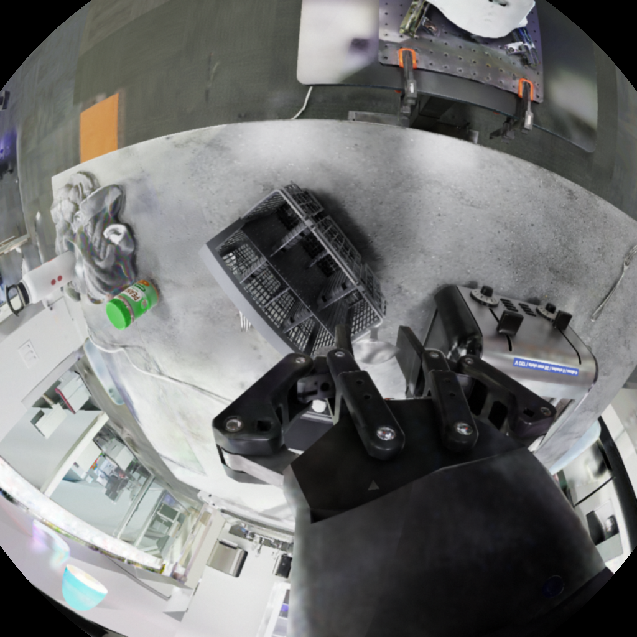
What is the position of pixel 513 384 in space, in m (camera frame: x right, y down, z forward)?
(0.088, 0.030, 0.097)

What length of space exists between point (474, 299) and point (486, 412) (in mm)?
307

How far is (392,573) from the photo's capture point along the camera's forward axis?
26 mm

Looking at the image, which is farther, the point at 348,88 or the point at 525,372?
the point at 348,88

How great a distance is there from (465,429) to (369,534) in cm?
5.1

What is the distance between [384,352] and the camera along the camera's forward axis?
0.141 m

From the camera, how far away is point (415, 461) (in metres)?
0.068

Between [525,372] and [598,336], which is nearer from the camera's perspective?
[525,372]

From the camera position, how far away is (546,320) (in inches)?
13.04

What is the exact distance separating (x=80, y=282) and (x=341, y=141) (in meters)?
0.734

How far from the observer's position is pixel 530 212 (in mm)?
318

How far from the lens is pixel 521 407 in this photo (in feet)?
0.269

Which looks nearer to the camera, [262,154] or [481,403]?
[481,403]

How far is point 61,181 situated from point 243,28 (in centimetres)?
127.4

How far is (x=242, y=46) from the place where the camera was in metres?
0.880

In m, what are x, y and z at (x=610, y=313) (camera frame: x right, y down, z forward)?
(0.640, -0.012, 0.339)

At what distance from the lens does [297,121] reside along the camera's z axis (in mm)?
337
